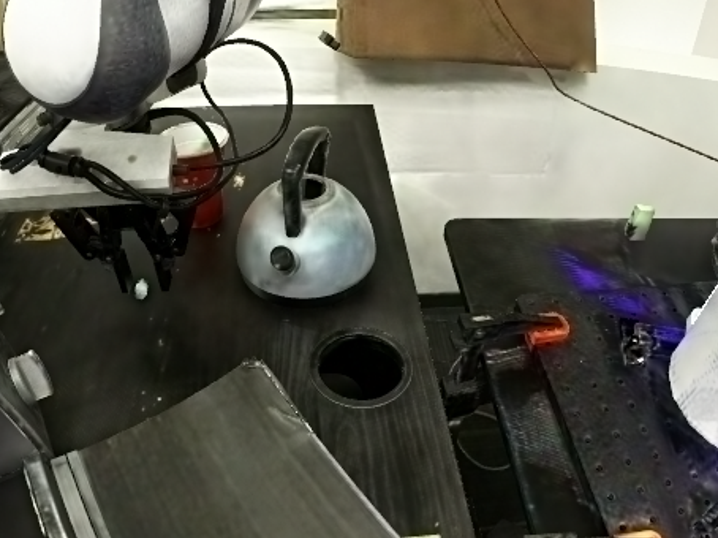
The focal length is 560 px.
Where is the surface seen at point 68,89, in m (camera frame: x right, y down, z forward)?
(-0.135, -0.079, 0.223)

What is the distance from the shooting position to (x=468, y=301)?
51.5 centimetres

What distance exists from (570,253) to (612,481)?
286 millimetres

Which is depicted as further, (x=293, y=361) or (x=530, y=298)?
(x=530, y=298)

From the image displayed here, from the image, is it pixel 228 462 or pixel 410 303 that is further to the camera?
pixel 410 303

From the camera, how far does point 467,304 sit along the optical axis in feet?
1.691

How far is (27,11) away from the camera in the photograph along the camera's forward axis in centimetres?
20.1

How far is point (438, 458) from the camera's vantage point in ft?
1.314

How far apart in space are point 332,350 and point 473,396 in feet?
0.443

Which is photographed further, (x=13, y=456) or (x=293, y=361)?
(x=293, y=361)

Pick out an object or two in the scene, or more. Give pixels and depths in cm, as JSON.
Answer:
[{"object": "orange handled clamp", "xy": [470, 394], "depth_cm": 49.1}, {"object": "grey kettle", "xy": [312, 246], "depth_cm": 48.1}]

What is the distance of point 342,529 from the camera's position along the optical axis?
30.8 cm

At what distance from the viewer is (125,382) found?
44.0 cm

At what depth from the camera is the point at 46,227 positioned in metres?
0.592

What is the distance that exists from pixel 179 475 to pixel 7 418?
11.9cm

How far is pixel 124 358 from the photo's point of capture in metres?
0.459

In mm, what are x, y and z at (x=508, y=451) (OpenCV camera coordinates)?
(111, 141, 399)

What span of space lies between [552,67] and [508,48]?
10.9 cm
